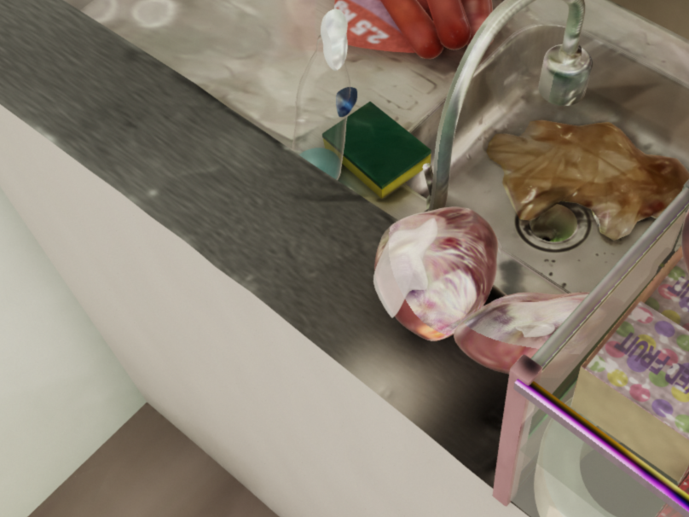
Operator: Guess how far the crumpled brown scrap near x=546, y=159 is from the lens.
Robot: about 1275 mm
Operator: What's the camera's distance to the surface at x=687, y=84?
Robot: about 1199 mm
Operator: Estimate the camera's range to the surface at x=299, y=282.
Robot: about 894 mm
Operator: How much distance separates the camera from the whole sausage near x=454, y=11?
Robot: about 1222 mm
